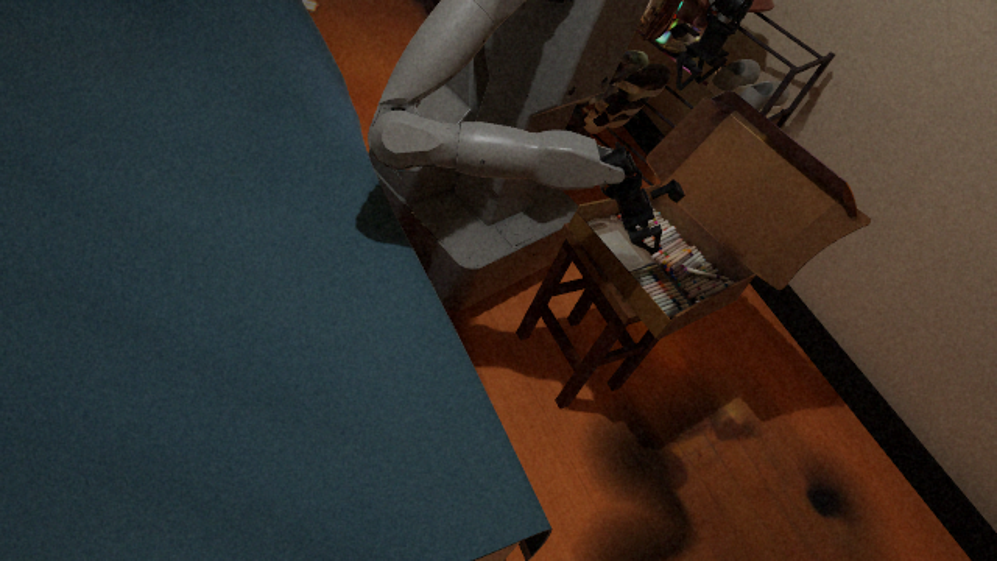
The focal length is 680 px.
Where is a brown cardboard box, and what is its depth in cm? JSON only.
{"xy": [723, 175], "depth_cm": 170.0}
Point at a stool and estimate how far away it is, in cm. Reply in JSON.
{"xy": [631, 352], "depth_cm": 181.7}
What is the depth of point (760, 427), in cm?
206.3
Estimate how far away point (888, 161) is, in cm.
199.5
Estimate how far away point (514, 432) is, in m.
1.801
